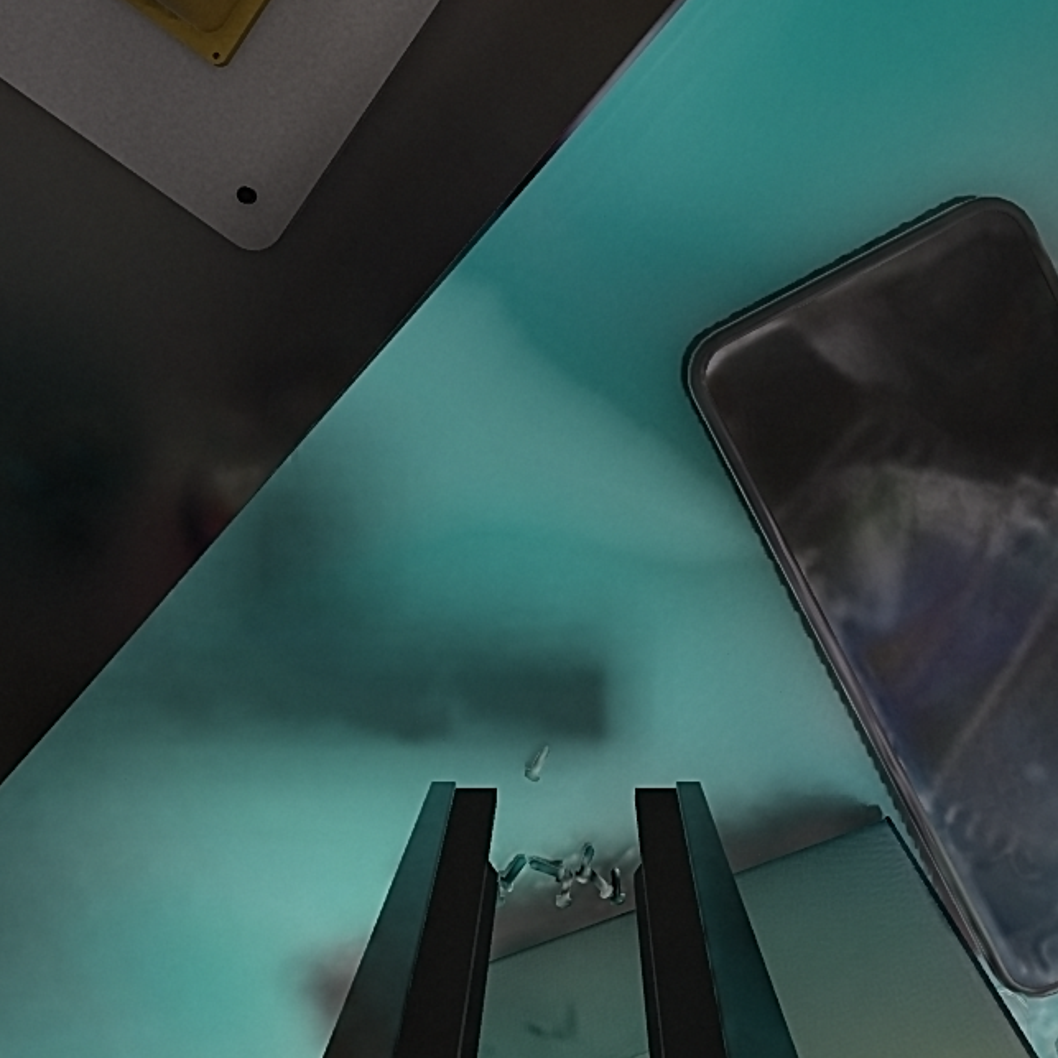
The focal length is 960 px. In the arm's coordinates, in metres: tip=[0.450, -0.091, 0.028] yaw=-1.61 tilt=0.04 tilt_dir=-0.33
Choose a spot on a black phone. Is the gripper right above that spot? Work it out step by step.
Black phone: at (994, 686)
Spot straight below the gripper: (565, 723)
Gap right in the image ≈ 0.095 m
Gap up in the image ≈ 0.014 m
Image right, in the arm's axes = (cos(yaw), sin(yaw)) = (cos(-1.61), sin(-1.61)) = (-0.039, -0.999)
Image up, in the arm's axes = (-sin(yaw), cos(yaw)) = (0.999, -0.039)
Move = gap right × image right + gap up × image up = 0.095 × (-0.039, -0.999) + 0.014 × (0.999, -0.039) = (0.010, -0.095) m
Goal = tip + move = (0.450, -0.091) + (0.010, -0.095) = (0.460, -0.186) m
Distance to move = √(0.010² + (-0.095)²) = 0.096 m
Lined up (within 0.02 m)? 0.096 ≥ 0.02, so no
